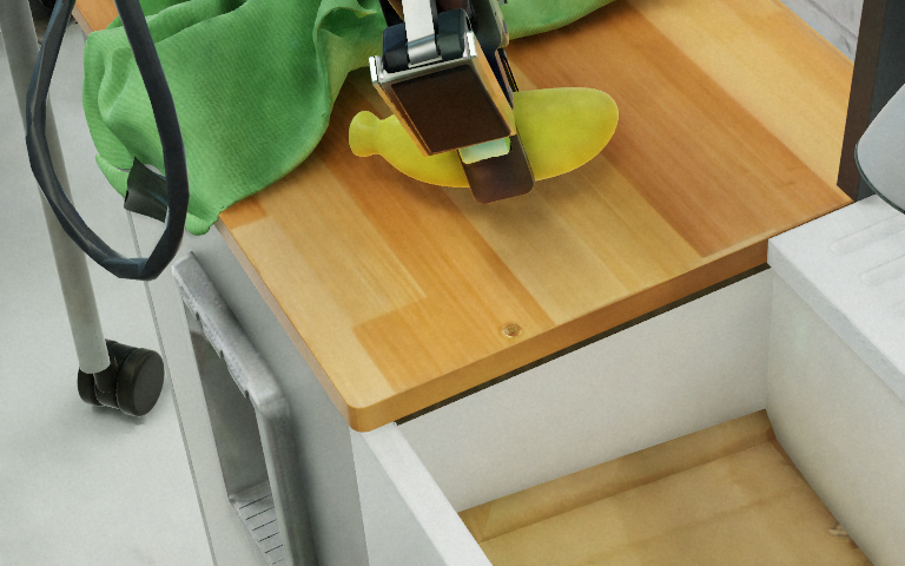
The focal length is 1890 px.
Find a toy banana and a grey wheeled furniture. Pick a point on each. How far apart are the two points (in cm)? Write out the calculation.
Toy banana: at (593, 116), depth ≈ 66.8 cm
Grey wheeled furniture: at (112, 368), depth ≈ 138.2 cm
Gap in the image plane ≈ 32.2 cm
Depth gap = 138.2 - 66.8 = 71.4 cm
Straight-line distance = √(gap in the image plane² + depth gap²) = √(32.2² + 71.4²) = 78.3 cm
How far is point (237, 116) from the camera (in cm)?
71.1
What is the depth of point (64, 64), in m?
1.766
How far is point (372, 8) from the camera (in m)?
0.727
